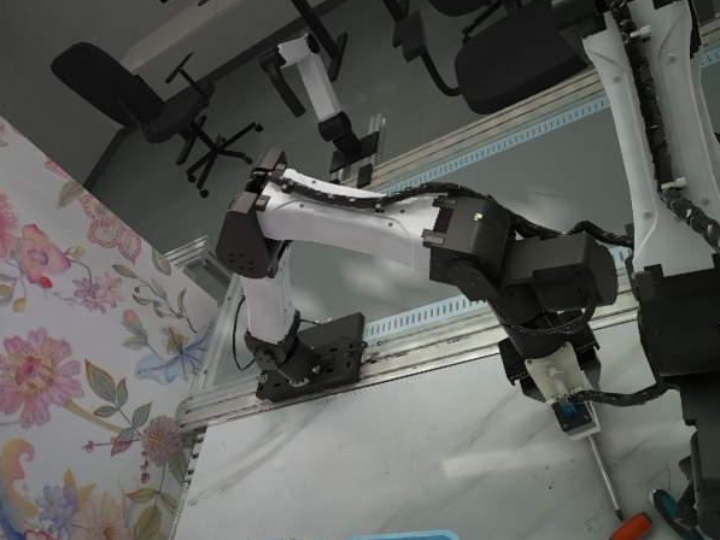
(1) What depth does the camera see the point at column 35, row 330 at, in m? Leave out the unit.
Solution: 0.939
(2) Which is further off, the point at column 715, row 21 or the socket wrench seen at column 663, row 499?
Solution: point at column 715, row 21
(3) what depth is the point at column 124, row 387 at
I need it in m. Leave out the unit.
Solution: 1.045
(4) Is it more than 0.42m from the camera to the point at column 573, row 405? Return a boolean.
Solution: True
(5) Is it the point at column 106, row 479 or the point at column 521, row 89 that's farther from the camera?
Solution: point at column 521, row 89
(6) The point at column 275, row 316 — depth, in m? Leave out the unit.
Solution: 0.797
